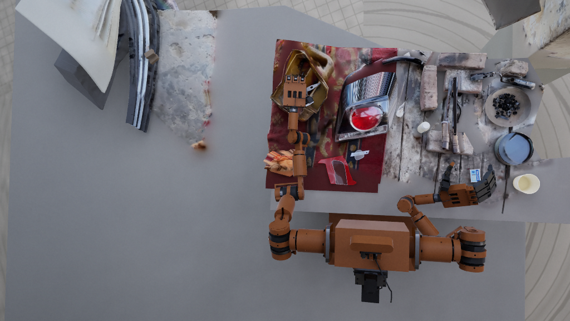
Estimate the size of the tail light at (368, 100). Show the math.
Actual size ≈ 33.4 cm
Edge pixels: (364, 137), (371, 75)
Size in pixels = √((371 − 364)² + (137 − 75)²) = 62 px
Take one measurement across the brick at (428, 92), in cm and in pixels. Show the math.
Actual size ≈ 23.1 cm
Edge pixels: (428, 65), (428, 110)
Size in pixels = 110 − 65 = 45 px
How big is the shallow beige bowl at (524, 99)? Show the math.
Actual size ≈ 20.4 cm
Edge pixels: (508, 86), (508, 126)
Size in pixels = 126 − 86 = 40 px
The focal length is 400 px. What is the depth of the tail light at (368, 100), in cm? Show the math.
Depth = focal length × actual size / size in pixels = 400 × 33.4 / 62 = 215.5 cm
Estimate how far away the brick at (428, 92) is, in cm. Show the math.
Depth = focal length × actual size / size in pixels = 400 × 23.1 / 45 = 205.3 cm
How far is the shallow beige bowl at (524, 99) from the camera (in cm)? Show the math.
Depth = focal length × actual size / size in pixels = 400 × 20.4 / 40 = 204.0 cm
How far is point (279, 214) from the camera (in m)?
1.851
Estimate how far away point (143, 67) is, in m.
3.276
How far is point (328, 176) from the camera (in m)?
2.231
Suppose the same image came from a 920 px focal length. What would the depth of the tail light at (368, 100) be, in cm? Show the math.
Depth = focal length × actual size / size in pixels = 920 × 33.4 / 62 = 495.6 cm
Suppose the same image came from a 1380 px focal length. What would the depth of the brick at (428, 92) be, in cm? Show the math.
Depth = focal length × actual size / size in pixels = 1380 × 23.1 / 45 = 708.4 cm
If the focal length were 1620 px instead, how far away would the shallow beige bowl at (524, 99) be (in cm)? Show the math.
Depth = focal length × actual size / size in pixels = 1620 × 20.4 / 40 = 826.2 cm
